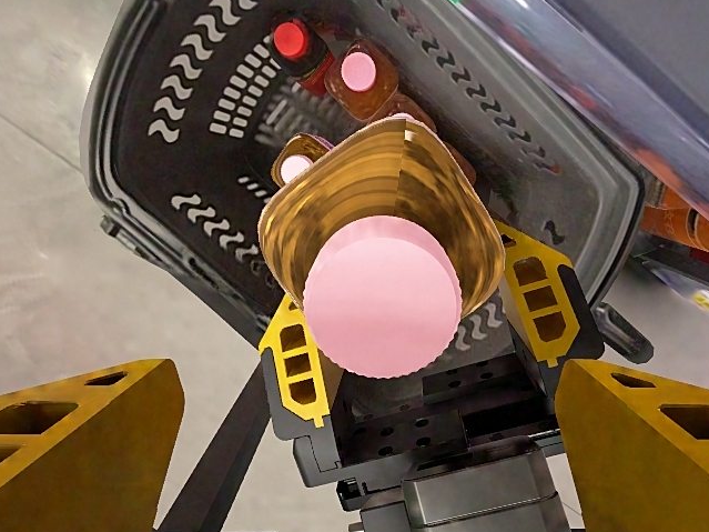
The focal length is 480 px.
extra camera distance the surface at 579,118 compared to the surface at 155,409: 325 millimetres
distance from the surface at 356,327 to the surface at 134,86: 440 millimetres
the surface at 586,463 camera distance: 84 millimetres
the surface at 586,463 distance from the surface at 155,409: 80 millimetres
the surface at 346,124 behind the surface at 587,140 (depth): 345 millimetres
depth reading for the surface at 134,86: 461 millimetres
